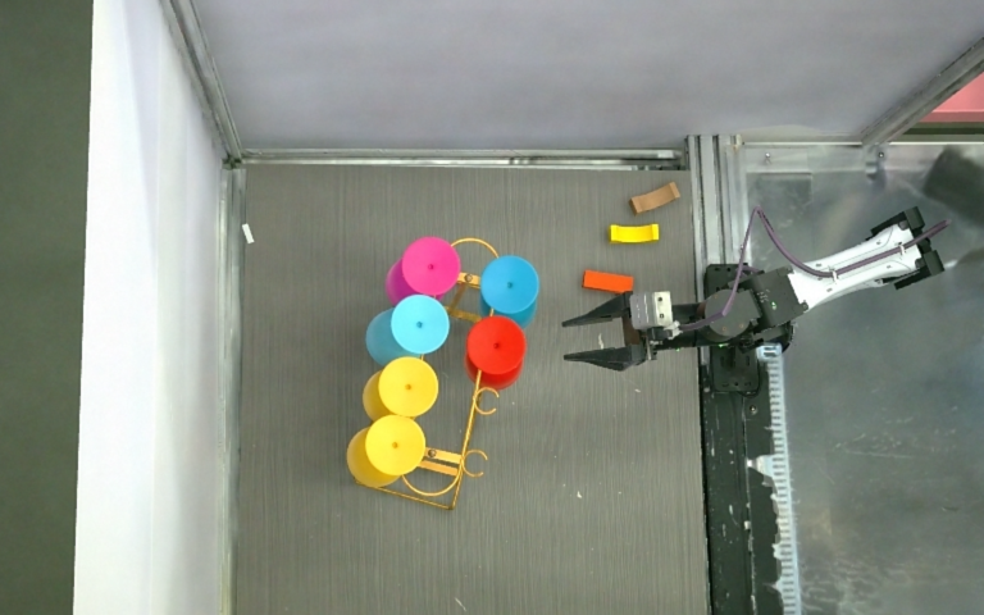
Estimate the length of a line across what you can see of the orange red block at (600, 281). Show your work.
Physical size: about 7.7 cm
Endpoints: (582, 278), (631, 286)
Size in the image = sqrt((631 - 582)^2 + (286 - 278)^2) = 50 px
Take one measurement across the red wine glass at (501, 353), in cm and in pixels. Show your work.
Physical size: about 7.2 cm
Endpoints: (466, 347), (522, 357)
Size in the image = sqrt((522 - 466)^2 + (357 - 347)^2) = 57 px
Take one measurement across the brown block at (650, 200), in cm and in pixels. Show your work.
Physical size: about 7.9 cm
Endpoints: (630, 208), (677, 190)
Size in the image = sqrt((677 - 630)^2 + (208 - 190)^2) = 50 px
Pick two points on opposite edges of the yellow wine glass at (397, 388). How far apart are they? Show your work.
Physical size: about 7.2 cm
Endpoints: (383, 369), (417, 415)
Size in the image = sqrt((417 - 383)^2 + (415 - 369)^2) = 57 px
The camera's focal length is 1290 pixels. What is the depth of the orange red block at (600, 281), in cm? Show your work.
Depth = focal length * physical size / size in the image = 1290 * 7.7 / 50 = 198.7 cm
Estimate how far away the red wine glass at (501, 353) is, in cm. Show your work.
Depth = focal length * physical size / size in the image = 1290 * 7.2 / 57 = 162.9 cm
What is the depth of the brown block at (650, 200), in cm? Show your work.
Depth = focal length * physical size / size in the image = 1290 * 7.9 / 50 = 203.8 cm
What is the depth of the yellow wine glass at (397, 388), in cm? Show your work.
Depth = focal length * physical size / size in the image = 1290 * 7.2 / 57 = 162.9 cm
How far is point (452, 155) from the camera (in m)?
2.073
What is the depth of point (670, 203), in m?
2.048
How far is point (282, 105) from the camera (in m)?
1.852
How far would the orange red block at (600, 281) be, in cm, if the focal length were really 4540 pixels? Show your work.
Depth = focal length * physical size / size in the image = 4540 * 7.7 / 50 = 699.2 cm
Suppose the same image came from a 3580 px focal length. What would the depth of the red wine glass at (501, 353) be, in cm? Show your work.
Depth = focal length * physical size / size in the image = 3580 * 7.2 / 57 = 452.2 cm
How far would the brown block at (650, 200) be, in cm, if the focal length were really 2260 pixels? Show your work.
Depth = focal length * physical size / size in the image = 2260 * 7.9 / 50 = 357.1 cm
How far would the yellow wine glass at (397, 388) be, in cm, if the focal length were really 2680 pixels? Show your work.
Depth = focal length * physical size / size in the image = 2680 * 7.2 / 57 = 338.5 cm
